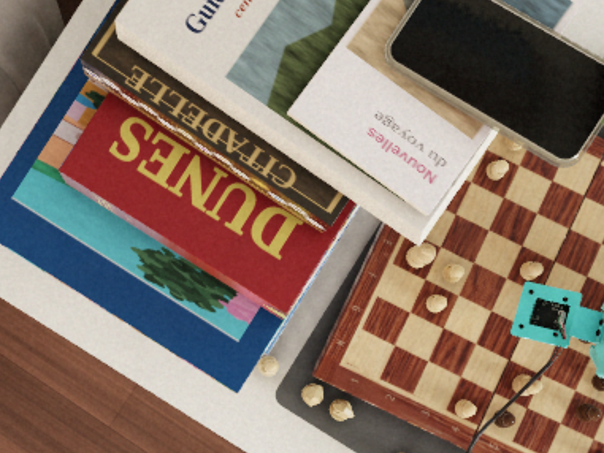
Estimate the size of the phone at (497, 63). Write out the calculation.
Physical size: about 13.6 cm
Endpoints: (407, 10), (602, 126)
Size in the image = sqrt((602 - 407)^2 + (126 - 10)^2) = 227 px
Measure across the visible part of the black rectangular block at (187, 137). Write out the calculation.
Physical size: about 19.9 cm
Endpoints: (82, 67), (325, 229)
Size in the image = sqrt((325 - 82)^2 + (229 - 67)^2) = 292 px
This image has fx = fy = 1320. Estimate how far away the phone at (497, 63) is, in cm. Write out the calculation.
Depth = focal length * physical size / size in the image = 1320 * 13.6 / 227 = 79.1 cm
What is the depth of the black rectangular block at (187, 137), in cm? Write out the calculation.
Depth = focal length * physical size / size in the image = 1320 * 19.9 / 292 = 90.0 cm
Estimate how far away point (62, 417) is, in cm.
186.7
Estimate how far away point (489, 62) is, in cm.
79.8
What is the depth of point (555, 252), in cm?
111.2
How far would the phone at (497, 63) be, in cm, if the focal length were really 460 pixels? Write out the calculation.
Depth = focal length * physical size / size in the image = 460 * 13.6 / 227 = 27.6 cm
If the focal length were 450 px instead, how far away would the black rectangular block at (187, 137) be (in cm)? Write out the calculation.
Depth = focal length * physical size / size in the image = 450 * 19.9 / 292 = 30.7 cm
